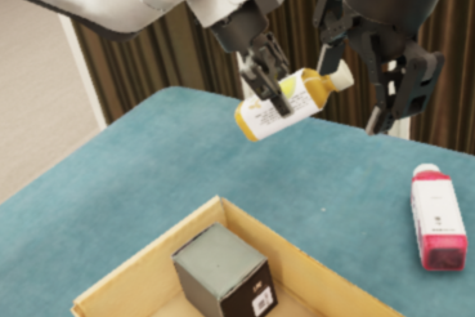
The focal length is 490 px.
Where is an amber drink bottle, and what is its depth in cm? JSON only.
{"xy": [305, 103], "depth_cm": 70.8}
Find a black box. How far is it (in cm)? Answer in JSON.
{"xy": [222, 277], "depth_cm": 63.4}
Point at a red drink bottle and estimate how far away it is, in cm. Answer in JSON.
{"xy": [430, 206], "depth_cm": 70.8}
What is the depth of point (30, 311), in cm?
78.9
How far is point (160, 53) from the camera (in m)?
1.468
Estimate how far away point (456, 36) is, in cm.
106.9
